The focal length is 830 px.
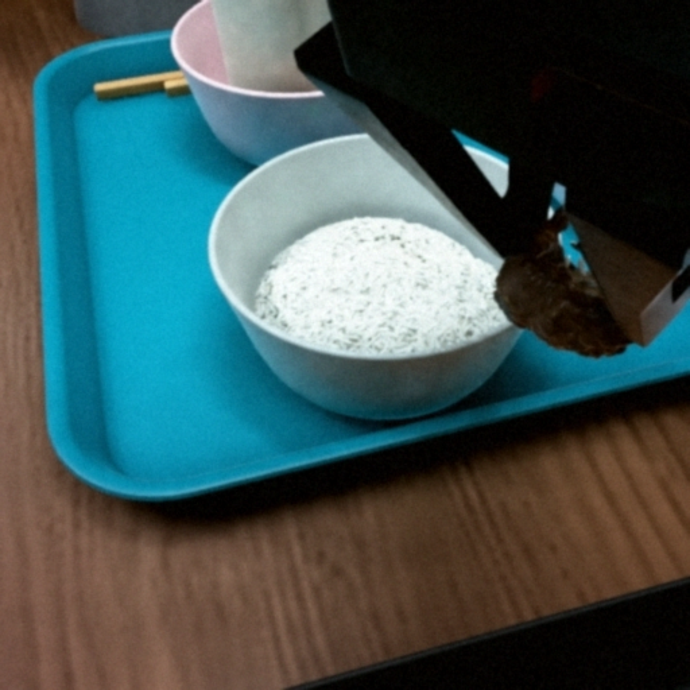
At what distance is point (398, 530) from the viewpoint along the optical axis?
0.262 m

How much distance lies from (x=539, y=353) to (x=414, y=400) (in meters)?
0.066

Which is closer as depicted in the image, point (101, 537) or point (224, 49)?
point (101, 537)

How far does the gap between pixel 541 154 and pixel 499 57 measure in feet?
0.052

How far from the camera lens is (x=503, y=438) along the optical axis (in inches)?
11.25

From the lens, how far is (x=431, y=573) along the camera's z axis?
252 mm

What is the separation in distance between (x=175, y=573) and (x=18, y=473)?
2.75 inches

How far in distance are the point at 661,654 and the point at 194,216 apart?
0.838 ft

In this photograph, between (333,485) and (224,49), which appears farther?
(224,49)

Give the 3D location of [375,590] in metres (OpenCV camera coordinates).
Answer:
(0.009, 0.073, 0.248)

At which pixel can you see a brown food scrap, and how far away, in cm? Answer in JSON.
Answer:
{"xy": [535, 262], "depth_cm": 19.3}

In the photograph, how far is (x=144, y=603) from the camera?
24.8cm

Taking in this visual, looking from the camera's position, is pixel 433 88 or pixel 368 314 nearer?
pixel 433 88

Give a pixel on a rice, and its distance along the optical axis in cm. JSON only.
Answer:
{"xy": [367, 278], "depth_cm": 29.4}

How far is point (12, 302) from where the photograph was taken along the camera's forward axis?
13.37 inches

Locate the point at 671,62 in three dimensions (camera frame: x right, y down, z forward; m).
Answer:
(0.037, -0.032, 0.095)

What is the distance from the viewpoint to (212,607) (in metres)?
0.246

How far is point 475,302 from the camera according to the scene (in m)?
0.292

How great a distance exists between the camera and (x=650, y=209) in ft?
0.364
